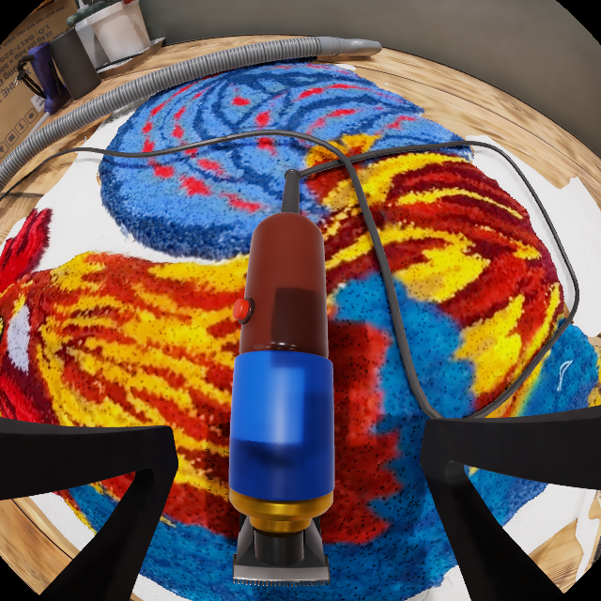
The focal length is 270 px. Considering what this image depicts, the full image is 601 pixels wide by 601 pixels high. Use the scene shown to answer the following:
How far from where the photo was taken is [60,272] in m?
0.159

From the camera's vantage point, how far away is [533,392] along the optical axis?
14.1 centimetres

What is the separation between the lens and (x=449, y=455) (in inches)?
1.92

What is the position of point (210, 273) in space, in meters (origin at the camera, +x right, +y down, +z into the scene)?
(-0.057, -0.017, 0.166)

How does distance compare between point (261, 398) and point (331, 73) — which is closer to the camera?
point (261, 398)

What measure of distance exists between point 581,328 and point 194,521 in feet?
1.148

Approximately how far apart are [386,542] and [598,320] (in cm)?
29.7

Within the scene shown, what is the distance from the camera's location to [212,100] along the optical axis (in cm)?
24.4

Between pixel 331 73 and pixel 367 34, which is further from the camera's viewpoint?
pixel 367 34

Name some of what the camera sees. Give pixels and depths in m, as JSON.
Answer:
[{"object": "shallow tray", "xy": [135, 60], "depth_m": 0.340}]

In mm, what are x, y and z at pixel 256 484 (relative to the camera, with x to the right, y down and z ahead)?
(-15, 64, 79)

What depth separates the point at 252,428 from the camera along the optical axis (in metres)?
0.089

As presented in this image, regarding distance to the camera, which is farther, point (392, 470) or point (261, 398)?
point (392, 470)

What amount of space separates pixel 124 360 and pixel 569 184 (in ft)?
1.769

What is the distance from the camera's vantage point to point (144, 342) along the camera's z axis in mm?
141

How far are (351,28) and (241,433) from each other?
2.049 ft

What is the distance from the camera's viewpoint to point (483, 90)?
1.000 feet

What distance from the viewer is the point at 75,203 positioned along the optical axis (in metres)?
0.204
